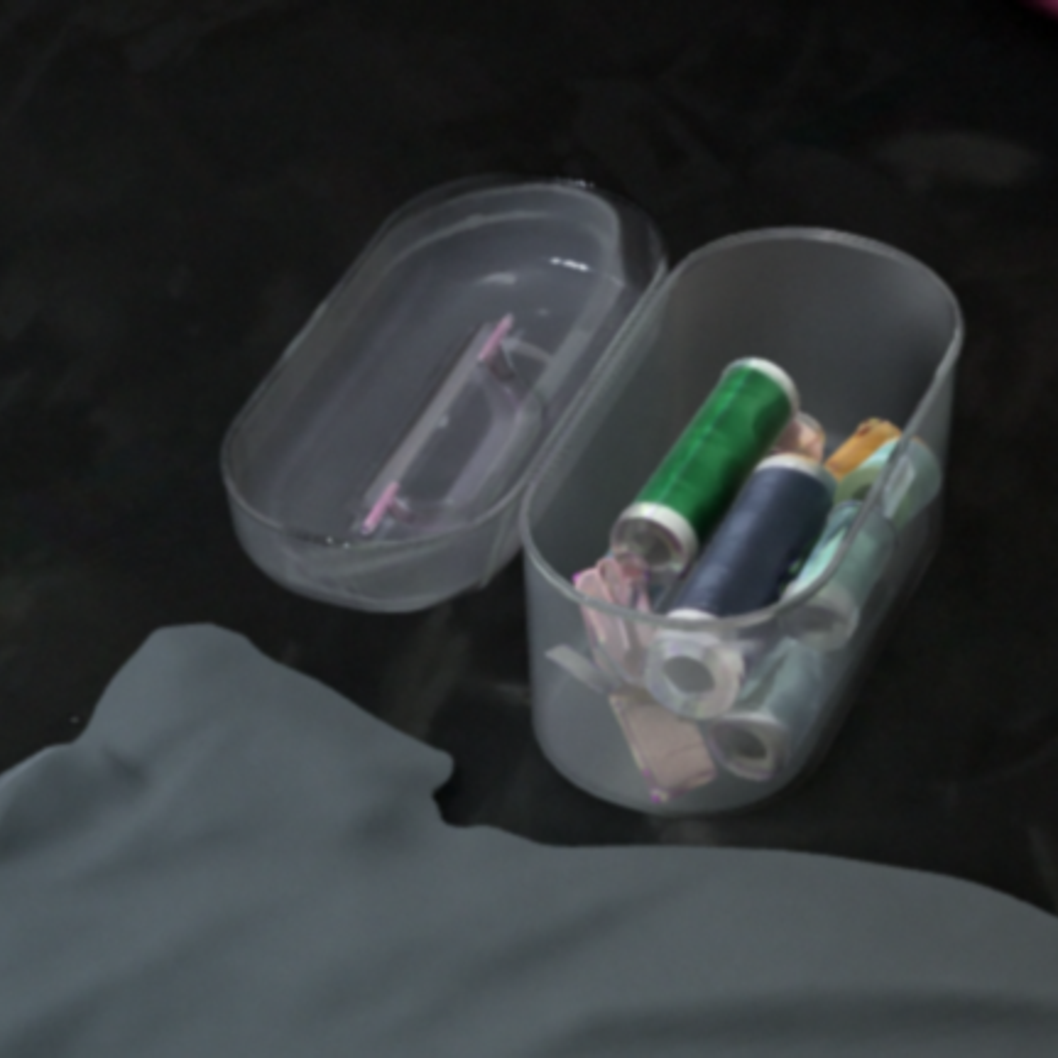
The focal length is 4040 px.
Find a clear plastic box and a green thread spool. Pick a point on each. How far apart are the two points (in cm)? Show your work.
Clear plastic box: at (459, 385), depth ≈ 85.5 cm
Green thread spool: at (704, 498), depth ≈ 83.9 cm
Gap in the image plane ≈ 5.6 cm
Depth gap = 85.5 - 83.9 = 1.6 cm
Straight-line distance = √(gap in the image plane² + depth gap²) = √(5.6² + 1.6²) = 5.8 cm
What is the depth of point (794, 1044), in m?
0.752
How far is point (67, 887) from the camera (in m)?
0.786
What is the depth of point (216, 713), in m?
0.818
